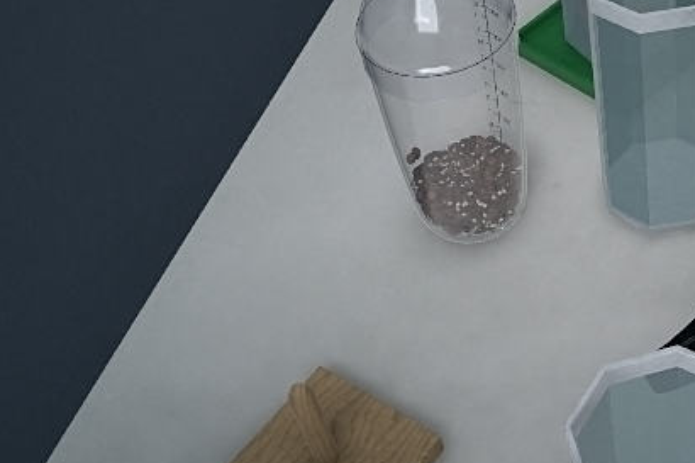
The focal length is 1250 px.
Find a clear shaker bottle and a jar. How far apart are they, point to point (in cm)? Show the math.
Clear shaker bottle: pixel (478, 178), depth ≈ 74.7 cm
Jar: pixel (643, 41), depth ≈ 67.1 cm
Difference in the image plane ≈ 11.5 cm
Depth difference = 74.7 - 67.1 = 7.6 cm
Distance = sqrt(difference in the image plane^2 + depth difference^2) = sqrt(11.5^2 + 7.6^2) = 13.8 cm
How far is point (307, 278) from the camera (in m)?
0.803
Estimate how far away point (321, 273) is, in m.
0.804
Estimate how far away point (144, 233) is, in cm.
143.4
